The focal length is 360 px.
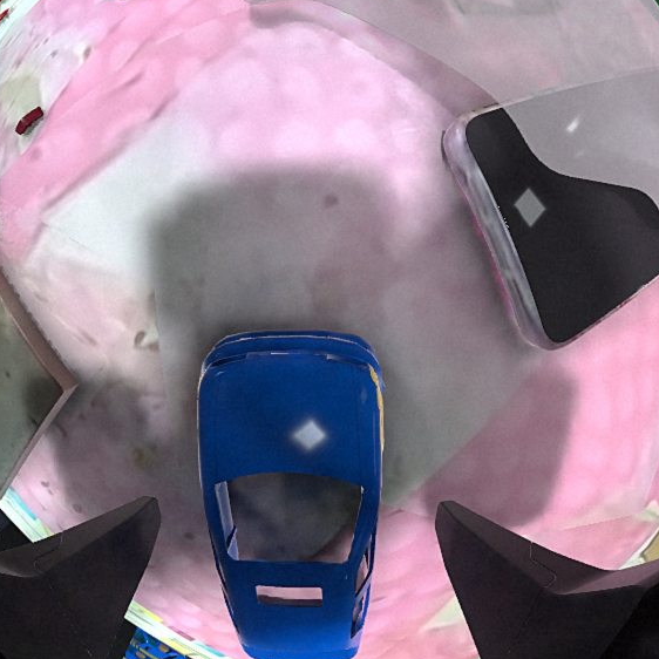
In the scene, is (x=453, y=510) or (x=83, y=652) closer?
(x=83, y=652)

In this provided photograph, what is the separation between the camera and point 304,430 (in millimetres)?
84

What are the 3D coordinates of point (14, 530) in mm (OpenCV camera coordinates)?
(-255, 167, 184)

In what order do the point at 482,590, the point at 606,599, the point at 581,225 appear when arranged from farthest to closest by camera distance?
the point at 581,225, the point at 482,590, the point at 606,599

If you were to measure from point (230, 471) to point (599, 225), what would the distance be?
12.9 cm

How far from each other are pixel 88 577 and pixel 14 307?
0.311 feet

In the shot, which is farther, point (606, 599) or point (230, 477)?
point (230, 477)

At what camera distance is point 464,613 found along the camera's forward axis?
0.071m

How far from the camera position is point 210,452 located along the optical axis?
0.277 feet

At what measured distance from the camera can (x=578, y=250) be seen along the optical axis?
9.0cm

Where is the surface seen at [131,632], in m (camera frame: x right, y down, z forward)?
(-0.162, 0.256, 0.196)

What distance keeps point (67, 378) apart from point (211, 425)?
2.47 inches

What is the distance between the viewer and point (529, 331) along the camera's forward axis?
97mm

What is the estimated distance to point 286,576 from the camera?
7.5 centimetres

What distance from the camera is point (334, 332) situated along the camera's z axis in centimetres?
10.3

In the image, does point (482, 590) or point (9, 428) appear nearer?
point (482, 590)

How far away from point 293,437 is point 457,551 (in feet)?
0.178

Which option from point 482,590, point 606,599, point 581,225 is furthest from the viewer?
point 581,225

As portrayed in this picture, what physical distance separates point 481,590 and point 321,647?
2.12 inches

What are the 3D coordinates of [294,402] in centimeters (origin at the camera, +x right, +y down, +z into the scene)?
(-0.8, 1.7, 8.5)

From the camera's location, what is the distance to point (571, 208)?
0.287 ft

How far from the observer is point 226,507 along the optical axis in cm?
10.7
